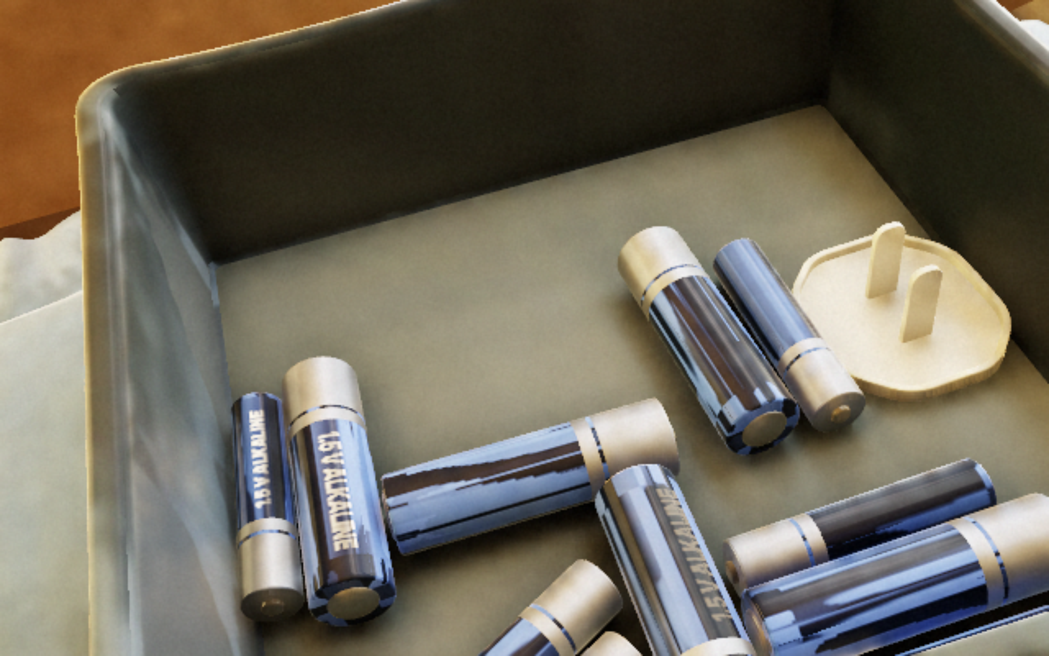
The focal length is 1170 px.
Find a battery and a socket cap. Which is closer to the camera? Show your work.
Battery: pixel (654, 564), depth ≈ 17.8 cm
Socket cap: pixel (921, 330), depth ≈ 21.7 cm
Compare the depths: 17.8 < 21.7
Closer to the camera: battery
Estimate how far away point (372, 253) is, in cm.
25.5
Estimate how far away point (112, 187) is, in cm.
20.8
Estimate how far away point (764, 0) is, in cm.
25.5
